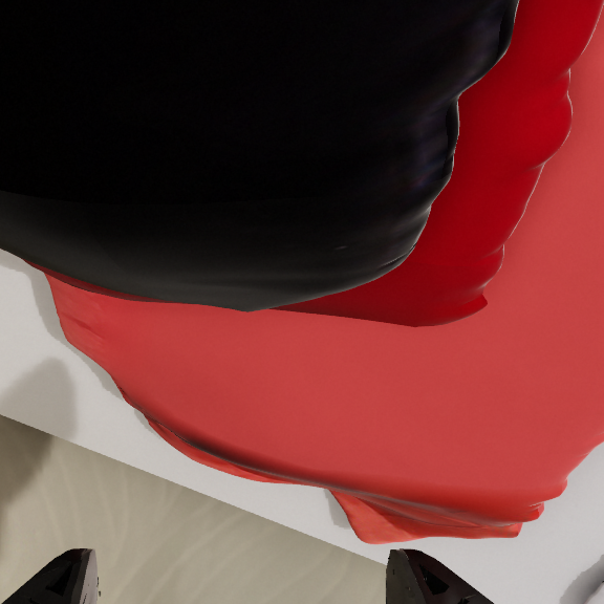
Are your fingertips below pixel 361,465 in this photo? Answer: Yes
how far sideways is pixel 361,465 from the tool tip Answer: Right 4.8 centimetres
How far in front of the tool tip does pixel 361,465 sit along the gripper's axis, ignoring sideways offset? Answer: Around 10.5 centimetres
